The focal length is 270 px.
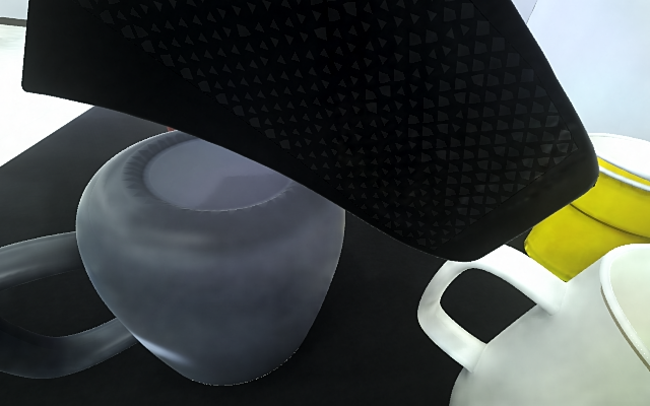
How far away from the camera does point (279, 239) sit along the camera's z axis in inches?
2.92

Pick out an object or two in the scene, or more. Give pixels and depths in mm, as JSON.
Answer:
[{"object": "blue-gray mug", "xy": [201, 284], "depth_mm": 67}]

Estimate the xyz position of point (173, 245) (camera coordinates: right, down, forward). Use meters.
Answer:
(-0.037, 0.010, 0.066)

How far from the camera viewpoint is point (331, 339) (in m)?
0.14

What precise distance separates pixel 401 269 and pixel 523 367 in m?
0.10

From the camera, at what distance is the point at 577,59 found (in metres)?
0.35

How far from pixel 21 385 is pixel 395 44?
0.582 ft

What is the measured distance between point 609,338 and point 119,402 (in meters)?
0.16

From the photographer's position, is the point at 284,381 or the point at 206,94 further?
the point at 284,381

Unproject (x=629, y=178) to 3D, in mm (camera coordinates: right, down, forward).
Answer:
(163, -13, 145)

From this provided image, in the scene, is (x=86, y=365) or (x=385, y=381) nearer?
(x=86, y=365)

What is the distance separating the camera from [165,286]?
0.07 m

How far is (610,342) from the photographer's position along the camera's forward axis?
0.06m

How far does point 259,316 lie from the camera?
78mm

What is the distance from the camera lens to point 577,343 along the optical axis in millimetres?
68

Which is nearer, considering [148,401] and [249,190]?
[249,190]

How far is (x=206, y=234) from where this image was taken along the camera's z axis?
0.225 ft

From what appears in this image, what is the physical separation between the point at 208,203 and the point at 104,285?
0.110ft
